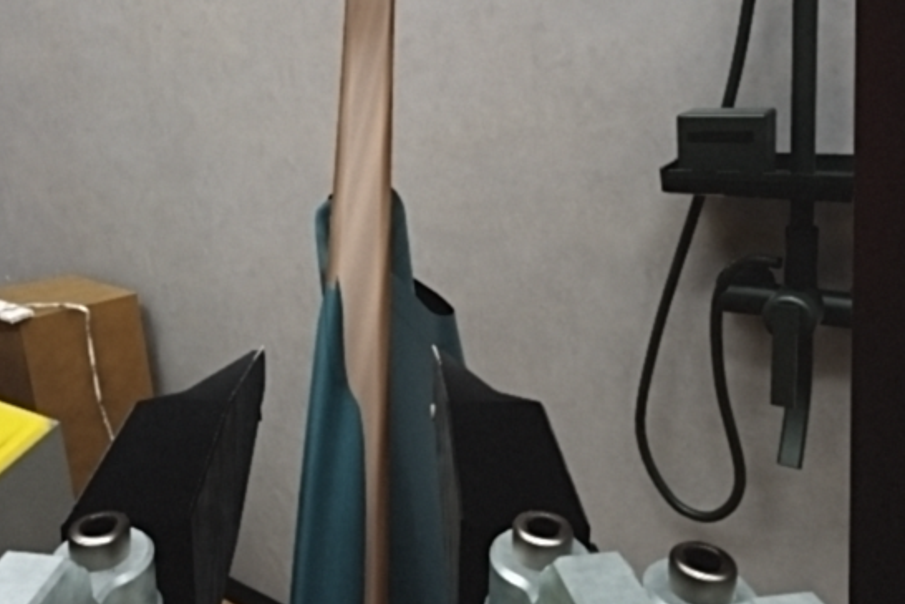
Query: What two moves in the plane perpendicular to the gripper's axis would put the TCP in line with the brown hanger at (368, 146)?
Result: 0.4 cm to the right and 3.2 cm up in the gripper's frame.
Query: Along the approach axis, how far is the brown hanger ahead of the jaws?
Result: 4.1 cm more.
